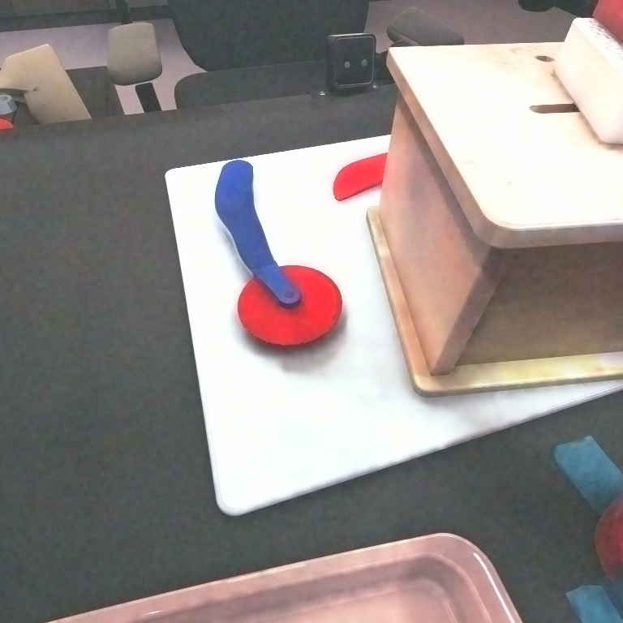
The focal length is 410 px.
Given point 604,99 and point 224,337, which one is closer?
point 604,99

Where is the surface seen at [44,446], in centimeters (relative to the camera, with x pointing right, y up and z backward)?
(-12.8, -6.5, -19.8)

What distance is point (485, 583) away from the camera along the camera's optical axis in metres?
0.153

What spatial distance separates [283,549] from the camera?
0.561 ft

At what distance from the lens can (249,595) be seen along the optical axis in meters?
0.151

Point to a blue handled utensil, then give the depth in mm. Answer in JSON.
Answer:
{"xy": [272, 290], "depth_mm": 231}

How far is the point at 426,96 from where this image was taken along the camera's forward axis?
0.597 ft

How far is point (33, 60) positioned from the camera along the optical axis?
97.5 cm

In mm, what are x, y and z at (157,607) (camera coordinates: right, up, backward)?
(-55, -106, -148)

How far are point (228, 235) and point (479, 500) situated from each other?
0.210 m

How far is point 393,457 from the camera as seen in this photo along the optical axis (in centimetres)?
19.1

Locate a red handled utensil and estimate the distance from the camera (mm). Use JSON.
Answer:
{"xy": [370, 172], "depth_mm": 330}

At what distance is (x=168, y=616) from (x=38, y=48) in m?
1.344

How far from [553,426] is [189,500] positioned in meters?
0.178

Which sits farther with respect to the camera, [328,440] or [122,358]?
[122,358]

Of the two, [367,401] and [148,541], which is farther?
[367,401]

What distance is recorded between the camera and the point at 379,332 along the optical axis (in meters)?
0.235

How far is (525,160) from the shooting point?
149 millimetres

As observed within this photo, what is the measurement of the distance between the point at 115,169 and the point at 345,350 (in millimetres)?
262
